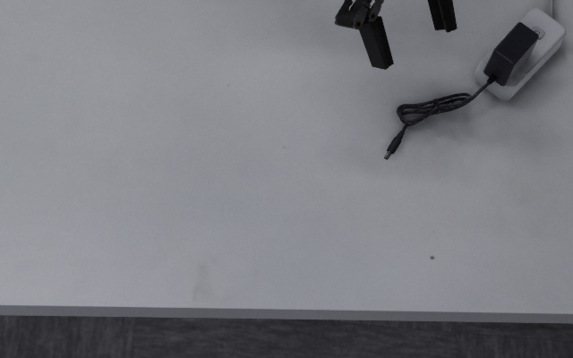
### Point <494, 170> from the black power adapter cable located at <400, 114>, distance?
0.12 metres.

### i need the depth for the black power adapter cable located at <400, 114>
1.88 metres.

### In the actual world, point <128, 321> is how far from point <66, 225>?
0.78 metres.

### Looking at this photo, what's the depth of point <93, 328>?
2.51 metres.

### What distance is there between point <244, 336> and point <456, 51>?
0.76 metres.

